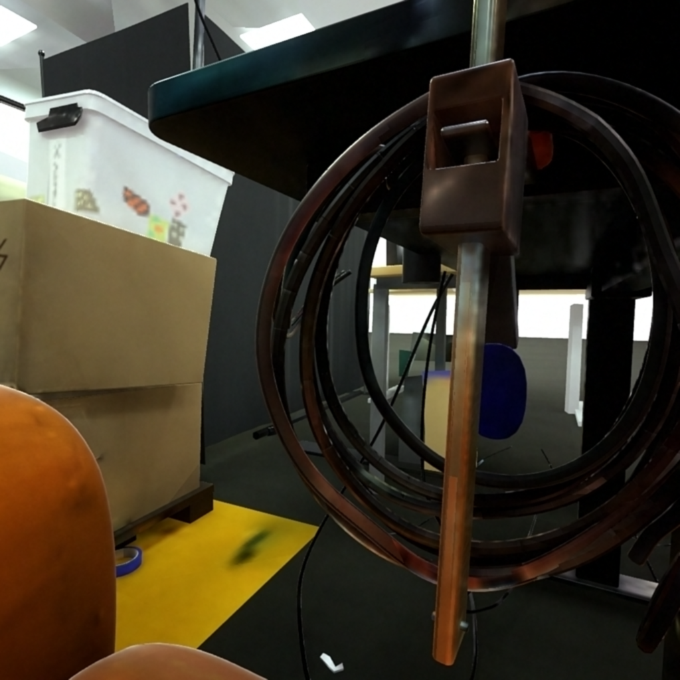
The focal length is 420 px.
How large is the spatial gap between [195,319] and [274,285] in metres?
1.026

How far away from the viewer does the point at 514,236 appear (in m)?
0.121

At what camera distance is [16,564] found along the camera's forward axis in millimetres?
227

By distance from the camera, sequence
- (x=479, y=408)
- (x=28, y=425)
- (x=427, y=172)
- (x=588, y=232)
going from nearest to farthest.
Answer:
(x=427, y=172), (x=479, y=408), (x=28, y=425), (x=588, y=232)

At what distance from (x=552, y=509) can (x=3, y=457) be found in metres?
0.290

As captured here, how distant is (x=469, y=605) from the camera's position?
3.012ft

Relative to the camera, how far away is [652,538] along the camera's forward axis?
6.13 inches

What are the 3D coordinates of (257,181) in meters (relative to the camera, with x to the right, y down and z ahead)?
(-0.058, -0.110, 0.294)

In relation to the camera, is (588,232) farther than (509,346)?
Yes

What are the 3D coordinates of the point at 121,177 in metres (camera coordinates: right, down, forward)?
(-0.494, -0.368, 0.958)

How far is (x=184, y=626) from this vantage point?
33.44 inches

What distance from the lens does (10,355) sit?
755mm

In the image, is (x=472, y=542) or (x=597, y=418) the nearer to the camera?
(x=472, y=542)

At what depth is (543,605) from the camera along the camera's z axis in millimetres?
920

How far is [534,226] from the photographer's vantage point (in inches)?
16.84

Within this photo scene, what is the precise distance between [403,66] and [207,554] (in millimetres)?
1209

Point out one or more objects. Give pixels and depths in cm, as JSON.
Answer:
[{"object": "black cable", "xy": [637, 180], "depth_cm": 12.9}]

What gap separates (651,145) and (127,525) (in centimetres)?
124.9
